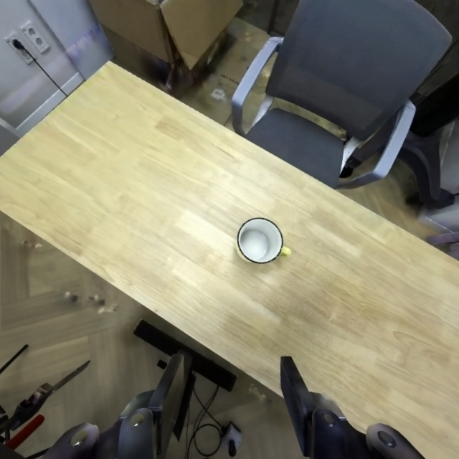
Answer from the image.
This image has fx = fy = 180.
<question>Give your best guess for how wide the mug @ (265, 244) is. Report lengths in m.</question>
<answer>0.104</answer>
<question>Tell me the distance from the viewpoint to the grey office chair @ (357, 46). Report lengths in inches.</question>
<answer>22.9</answer>
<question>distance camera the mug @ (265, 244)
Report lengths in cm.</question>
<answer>44.1</answer>
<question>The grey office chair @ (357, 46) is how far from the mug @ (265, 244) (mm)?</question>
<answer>731</answer>
